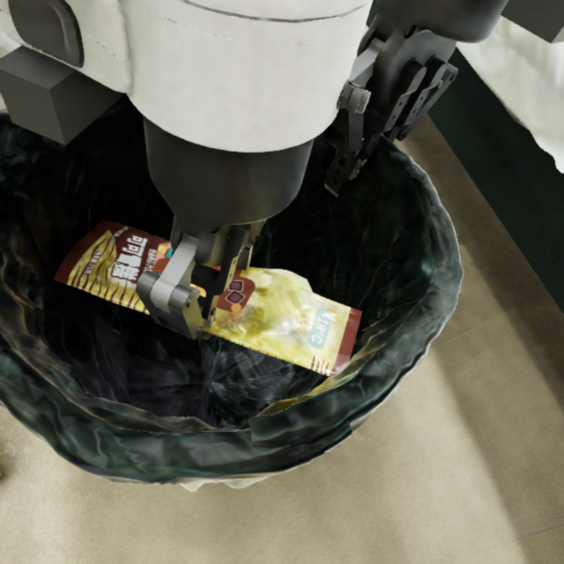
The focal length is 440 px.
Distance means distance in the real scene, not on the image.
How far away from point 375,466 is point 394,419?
0.065 m

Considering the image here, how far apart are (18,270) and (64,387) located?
9.2cm

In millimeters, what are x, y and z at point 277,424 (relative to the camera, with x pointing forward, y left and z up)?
(178, 2, -57)

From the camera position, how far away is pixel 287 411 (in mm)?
183

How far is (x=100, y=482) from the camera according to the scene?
456mm

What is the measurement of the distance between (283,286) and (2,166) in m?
0.177

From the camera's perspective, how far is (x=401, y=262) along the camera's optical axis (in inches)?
10.87

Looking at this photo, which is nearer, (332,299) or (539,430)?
(332,299)

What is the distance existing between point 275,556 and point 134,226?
1.159 feet

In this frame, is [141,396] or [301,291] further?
[141,396]

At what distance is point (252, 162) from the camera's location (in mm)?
169

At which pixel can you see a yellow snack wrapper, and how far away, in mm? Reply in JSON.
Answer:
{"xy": [293, 332], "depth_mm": 278}

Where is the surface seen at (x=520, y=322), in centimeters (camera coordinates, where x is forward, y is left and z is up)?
(67.0, -36.3, -6.1)

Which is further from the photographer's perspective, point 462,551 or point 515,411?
point 515,411

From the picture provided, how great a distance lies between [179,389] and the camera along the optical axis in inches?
17.20

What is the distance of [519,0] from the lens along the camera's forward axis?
18.0 centimetres

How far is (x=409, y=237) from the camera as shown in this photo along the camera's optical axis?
277mm

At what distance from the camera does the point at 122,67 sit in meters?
0.145
